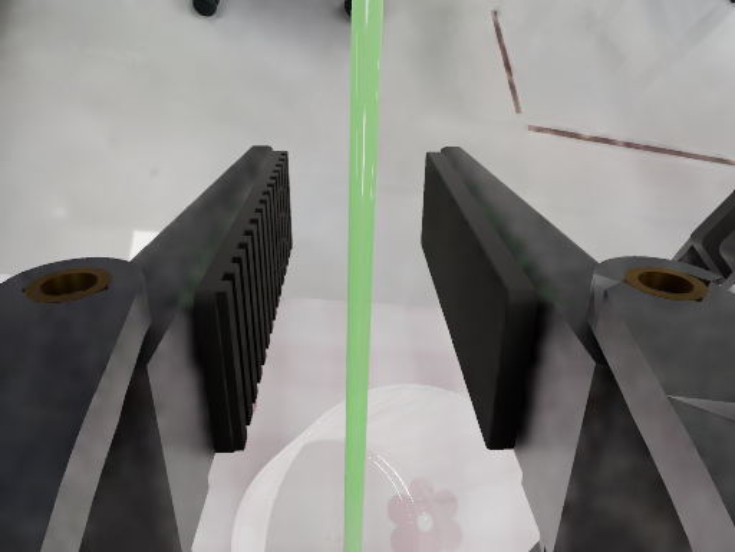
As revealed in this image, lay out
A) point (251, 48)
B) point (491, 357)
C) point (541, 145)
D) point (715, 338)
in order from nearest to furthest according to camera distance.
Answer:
point (715, 338) < point (491, 357) < point (251, 48) < point (541, 145)

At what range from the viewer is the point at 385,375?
0.25 meters

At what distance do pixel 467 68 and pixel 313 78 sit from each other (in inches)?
17.78

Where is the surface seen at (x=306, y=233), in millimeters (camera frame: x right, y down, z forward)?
(-129, -90, 1169)

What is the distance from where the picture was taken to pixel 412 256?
1225mm

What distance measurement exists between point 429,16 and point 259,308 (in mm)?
1667

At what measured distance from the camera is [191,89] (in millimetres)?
1225

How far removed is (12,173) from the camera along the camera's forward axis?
1034 mm

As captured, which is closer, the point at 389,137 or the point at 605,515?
the point at 605,515

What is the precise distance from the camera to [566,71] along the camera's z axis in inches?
64.62

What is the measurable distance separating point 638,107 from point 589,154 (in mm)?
310

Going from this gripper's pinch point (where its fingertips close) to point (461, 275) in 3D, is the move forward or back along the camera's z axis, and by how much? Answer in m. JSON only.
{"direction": "back", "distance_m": 0.037}

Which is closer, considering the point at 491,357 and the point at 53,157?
the point at 491,357

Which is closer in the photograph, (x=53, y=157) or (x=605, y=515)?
(x=605, y=515)

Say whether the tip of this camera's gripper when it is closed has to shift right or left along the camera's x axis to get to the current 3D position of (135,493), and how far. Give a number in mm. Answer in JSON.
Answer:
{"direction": "left", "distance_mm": 17}

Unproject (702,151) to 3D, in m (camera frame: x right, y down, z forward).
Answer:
(1.024, -0.379, 1.684)

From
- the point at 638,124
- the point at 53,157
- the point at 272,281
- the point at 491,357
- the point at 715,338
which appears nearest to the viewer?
the point at 715,338

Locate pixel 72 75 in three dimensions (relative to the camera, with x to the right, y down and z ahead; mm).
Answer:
(-616, -418, 1152)

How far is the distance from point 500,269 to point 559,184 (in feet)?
4.89

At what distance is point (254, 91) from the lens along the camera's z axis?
1.27m

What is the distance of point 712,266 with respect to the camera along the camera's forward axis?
0.385ft

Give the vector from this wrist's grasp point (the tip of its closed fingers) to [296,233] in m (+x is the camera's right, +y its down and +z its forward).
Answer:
(-0.148, -0.074, 1.049)

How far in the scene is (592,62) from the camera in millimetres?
1695

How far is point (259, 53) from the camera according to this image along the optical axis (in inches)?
52.03

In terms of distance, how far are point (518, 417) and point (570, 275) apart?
17 mm

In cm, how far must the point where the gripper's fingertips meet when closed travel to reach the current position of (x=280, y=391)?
14.4
